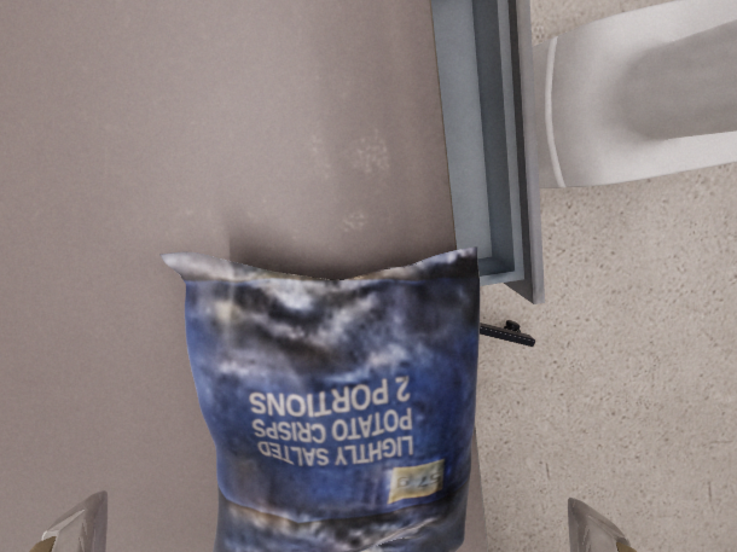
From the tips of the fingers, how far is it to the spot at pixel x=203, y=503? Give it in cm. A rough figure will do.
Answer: 11
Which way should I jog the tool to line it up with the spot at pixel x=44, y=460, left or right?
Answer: left
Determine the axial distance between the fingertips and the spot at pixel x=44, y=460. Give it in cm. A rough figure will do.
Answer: 5
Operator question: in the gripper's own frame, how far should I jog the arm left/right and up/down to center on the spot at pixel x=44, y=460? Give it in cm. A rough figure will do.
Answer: left by 17, then down by 2
